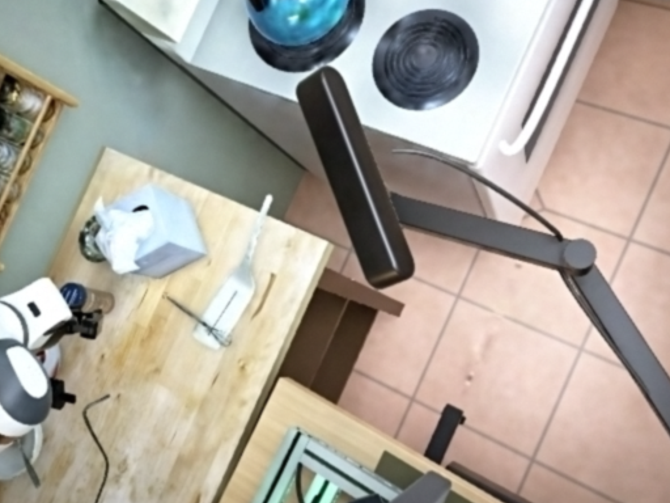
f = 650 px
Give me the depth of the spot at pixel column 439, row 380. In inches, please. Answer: 75.6 in or so.
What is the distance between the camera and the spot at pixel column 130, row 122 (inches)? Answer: 53.9 in or so.
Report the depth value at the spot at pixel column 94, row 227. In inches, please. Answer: 50.3 in or so.
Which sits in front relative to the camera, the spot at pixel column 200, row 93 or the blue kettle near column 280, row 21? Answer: Pretty sure it's the blue kettle near column 280, row 21.
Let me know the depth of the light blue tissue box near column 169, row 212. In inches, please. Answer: About 44.5 in from the camera.
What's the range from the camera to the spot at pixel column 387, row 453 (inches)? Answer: The depth is 40.4 in.
